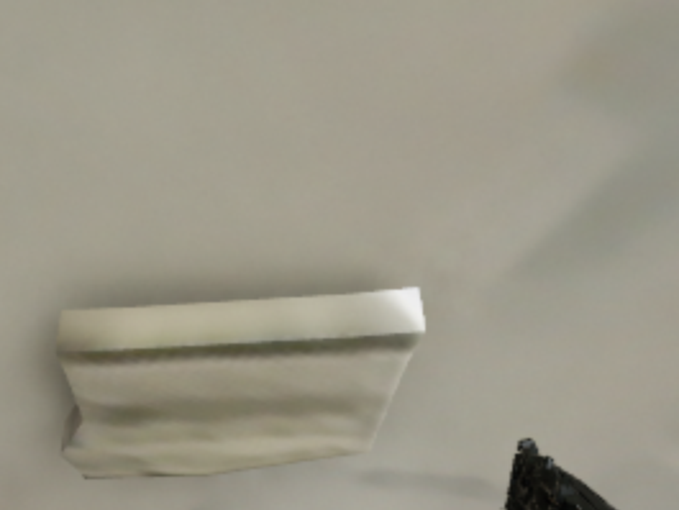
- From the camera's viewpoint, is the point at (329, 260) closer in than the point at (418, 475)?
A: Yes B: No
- A
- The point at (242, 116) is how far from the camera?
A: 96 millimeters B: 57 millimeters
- A
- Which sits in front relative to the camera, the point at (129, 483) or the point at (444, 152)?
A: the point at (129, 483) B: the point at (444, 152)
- B
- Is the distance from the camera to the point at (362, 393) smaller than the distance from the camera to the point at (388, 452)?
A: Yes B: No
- A
